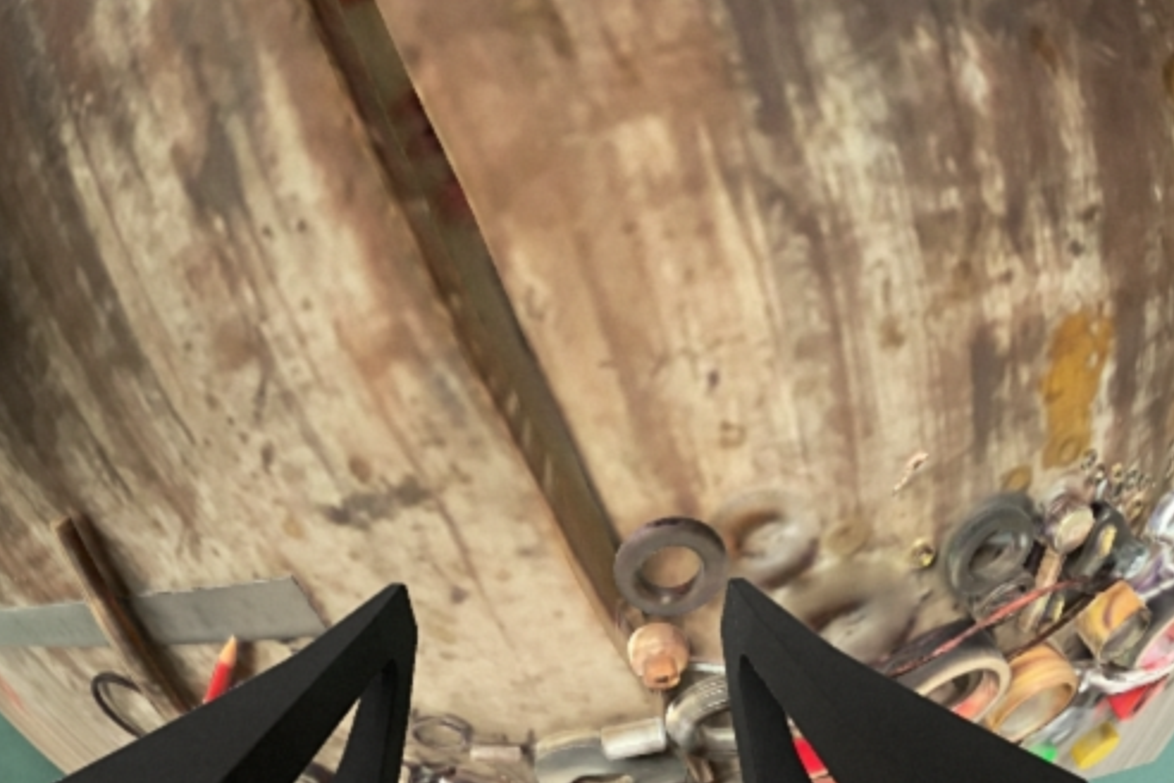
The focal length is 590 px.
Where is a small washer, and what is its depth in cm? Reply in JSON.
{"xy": [693, 531], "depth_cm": 14.1}
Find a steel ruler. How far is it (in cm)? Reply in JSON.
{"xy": [192, 619], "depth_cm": 17.0}
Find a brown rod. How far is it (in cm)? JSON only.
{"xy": [115, 624], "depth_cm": 16.3}
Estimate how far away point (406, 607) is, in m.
0.105
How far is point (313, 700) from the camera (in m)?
0.065
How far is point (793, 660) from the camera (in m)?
0.073
